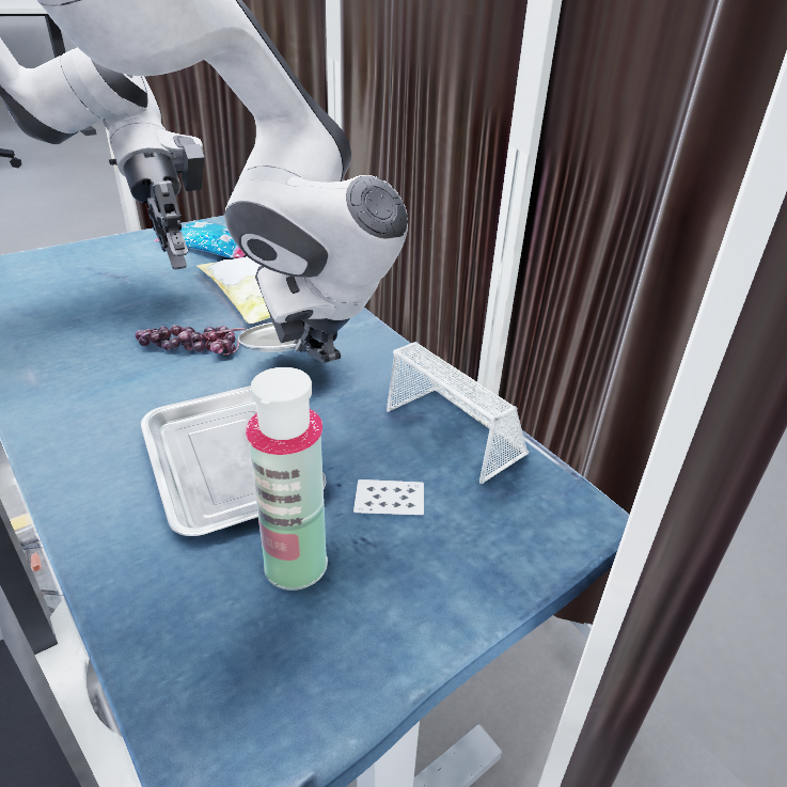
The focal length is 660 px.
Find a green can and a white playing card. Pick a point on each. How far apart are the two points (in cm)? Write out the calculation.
Green can: pixel (293, 525), depth ≈ 64.9 cm
White playing card: pixel (365, 501), depth ≈ 81.6 cm
Offset across the image ≈ 5.0 cm
Depth offset = 81.6 - 64.9 = 16.7 cm
Total distance = √(offset across the image² + depth offset²) = √(5.0² + 16.7²) = 17.4 cm
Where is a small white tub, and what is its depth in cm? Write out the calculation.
Location: (280, 425)
Edge pixels: (258, 422), (309, 418)
Apparent size = √((309 - 258)² + (422 - 418)²) = 51 px
Actual size ≈ 4.6 cm
Depth = focal length · actual size / apparent size = 660 · 4.6 / 51 = 59.5 cm
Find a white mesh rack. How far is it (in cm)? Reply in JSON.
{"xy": [459, 395], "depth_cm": 83.2}
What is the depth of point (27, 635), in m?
1.260
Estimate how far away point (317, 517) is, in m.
0.667
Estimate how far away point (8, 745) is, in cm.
70.7
